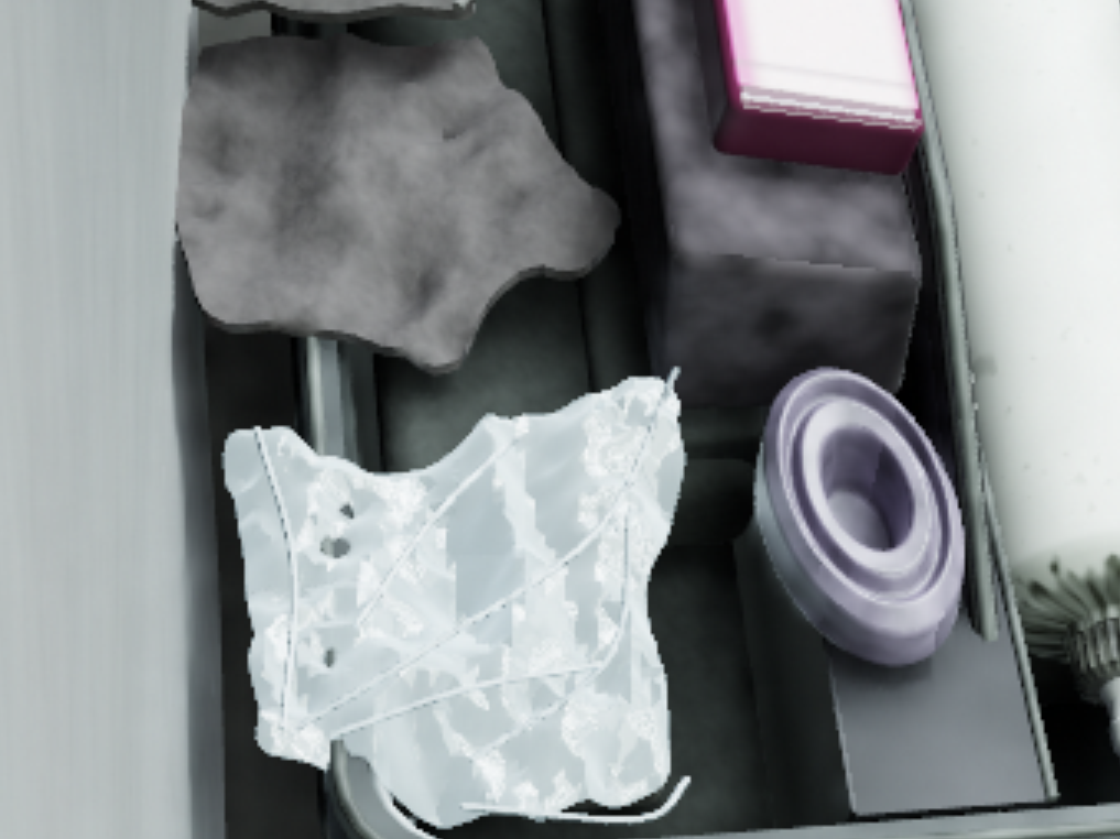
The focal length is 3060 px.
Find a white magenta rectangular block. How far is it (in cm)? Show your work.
Pixel: (778, 87)
Edge pixels: (701, 62), (911, 62)
Span in the image = 911 - 701 = 210 px
Actual span ~ 4.3 cm
Distance from the camera = focal length * actual span / span in the image = 3060 * 4.3 / 210 = 62.7 cm
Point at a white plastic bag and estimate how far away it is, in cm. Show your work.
Pixel: (573, 513)
Edge pixels: (251, 646), (643, 596)
Span in the image = sqrt((643 - 251)**2 + (646 - 596)**2) = 395 px
Actual span ~ 7.7 cm
Distance from the camera = focal length * actual span / span in the image = 3060 * 7.7 / 395 = 59.7 cm
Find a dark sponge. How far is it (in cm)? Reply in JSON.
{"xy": [725, 272], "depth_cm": 60.9}
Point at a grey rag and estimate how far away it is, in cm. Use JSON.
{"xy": [282, 196], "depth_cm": 66.1}
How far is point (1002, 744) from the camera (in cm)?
61.0
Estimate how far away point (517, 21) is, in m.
0.711
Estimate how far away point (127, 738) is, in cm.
36.9
